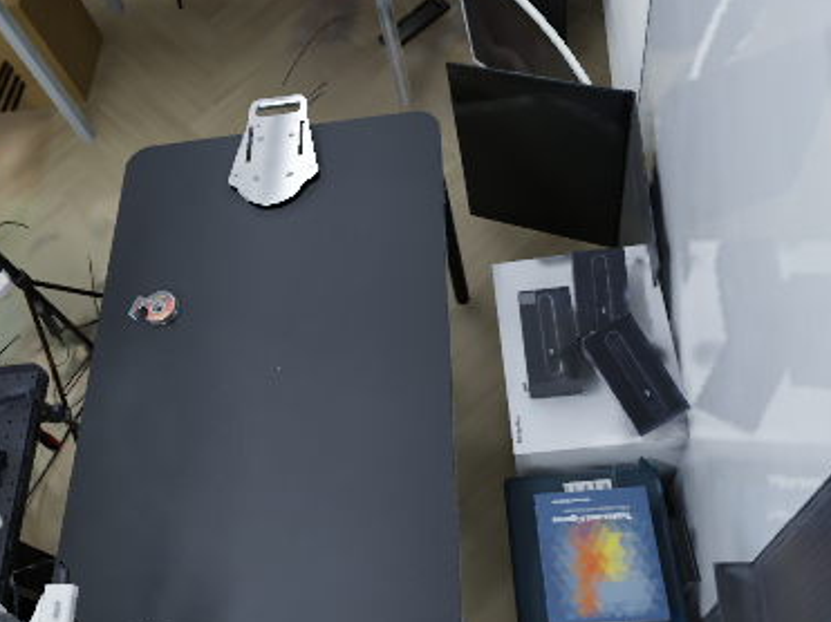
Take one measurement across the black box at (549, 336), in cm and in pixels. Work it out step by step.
True span ~ 21.2 cm
Edges: (543, 288), (557, 395)
Span in the image = sqrt((557 - 543)**2 + (395 - 288)**2) = 108 px
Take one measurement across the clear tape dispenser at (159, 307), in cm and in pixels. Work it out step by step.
True span ~ 9.4 cm
Edges: (132, 307), (178, 307)
Span in the image = 178 - 132 = 46 px
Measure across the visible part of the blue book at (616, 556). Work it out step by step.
True span ~ 20.4 cm
Edges: (542, 565), (658, 552)
Span in the image = sqrt((658 - 542)**2 + (565 - 552)**2) = 117 px
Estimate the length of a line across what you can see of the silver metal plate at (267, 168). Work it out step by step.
True span ~ 16.8 cm
Edges: (235, 159), (313, 147)
Span in the image = sqrt((313 - 235)**2 + (159 - 147)**2) = 79 px
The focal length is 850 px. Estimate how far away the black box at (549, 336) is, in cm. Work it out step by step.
Distance = focal length * true span / span in the image = 850 * 21.2 / 108 = 166.9 cm
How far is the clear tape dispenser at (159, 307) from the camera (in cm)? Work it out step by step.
Distance = focal length * true span / span in the image = 850 * 9.4 / 46 = 173.7 cm
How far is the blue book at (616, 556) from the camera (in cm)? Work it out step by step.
Distance = focal length * true span / span in the image = 850 * 20.4 / 117 = 148.2 cm
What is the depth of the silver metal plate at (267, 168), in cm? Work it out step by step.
Distance = focal length * true span / span in the image = 850 * 16.8 / 79 = 180.8 cm
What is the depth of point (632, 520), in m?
1.525
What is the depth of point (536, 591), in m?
1.537
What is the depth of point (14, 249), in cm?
282.0
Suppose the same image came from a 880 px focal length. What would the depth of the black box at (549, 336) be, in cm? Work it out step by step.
Distance = focal length * true span / span in the image = 880 * 21.2 / 108 = 172.7 cm
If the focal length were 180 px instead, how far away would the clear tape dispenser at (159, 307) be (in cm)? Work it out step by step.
Distance = focal length * true span / span in the image = 180 * 9.4 / 46 = 36.8 cm
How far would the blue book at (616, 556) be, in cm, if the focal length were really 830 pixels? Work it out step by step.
Distance = focal length * true span / span in the image = 830 * 20.4 / 117 = 144.7 cm
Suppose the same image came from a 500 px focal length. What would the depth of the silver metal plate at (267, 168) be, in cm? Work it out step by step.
Distance = focal length * true span / span in the image = 500 * 16.8 / 79 = 106.3 cm
